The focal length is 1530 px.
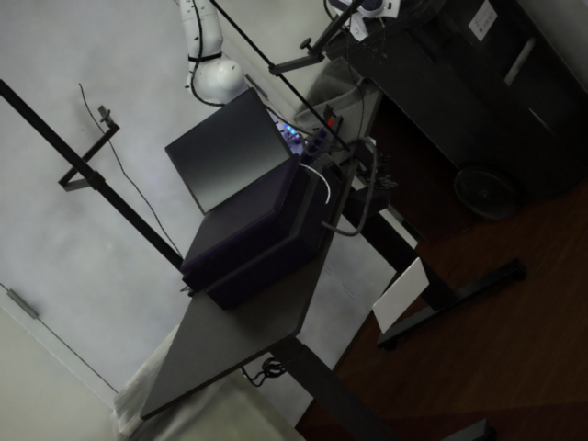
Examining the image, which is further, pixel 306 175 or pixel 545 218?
pixel 545 218

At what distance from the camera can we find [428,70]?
5073mm

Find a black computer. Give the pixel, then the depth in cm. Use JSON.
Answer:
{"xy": [232, 166], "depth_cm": 445.0}

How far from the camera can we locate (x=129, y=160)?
518.7 centimetres

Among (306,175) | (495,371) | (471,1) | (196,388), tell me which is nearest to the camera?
(196,388)

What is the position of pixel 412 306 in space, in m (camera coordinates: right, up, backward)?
(0.422, -0.305, -5.445)

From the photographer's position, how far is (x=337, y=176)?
4.482 m

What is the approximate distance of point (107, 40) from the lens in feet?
17.112

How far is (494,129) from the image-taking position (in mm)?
5143

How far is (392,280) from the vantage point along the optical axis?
18.811 ft

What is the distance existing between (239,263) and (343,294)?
1.381 meters

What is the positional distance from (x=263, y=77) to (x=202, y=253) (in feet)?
4.625

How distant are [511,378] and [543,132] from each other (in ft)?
3.144

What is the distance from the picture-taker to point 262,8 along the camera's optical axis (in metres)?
5.610

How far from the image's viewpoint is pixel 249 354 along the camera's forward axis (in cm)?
398.3

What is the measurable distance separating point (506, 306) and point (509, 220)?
53.4cm

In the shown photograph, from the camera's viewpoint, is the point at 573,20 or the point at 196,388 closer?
the point at 196,388

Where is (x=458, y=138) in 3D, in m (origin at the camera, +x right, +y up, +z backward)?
(0.567, 0.283, -5.273)
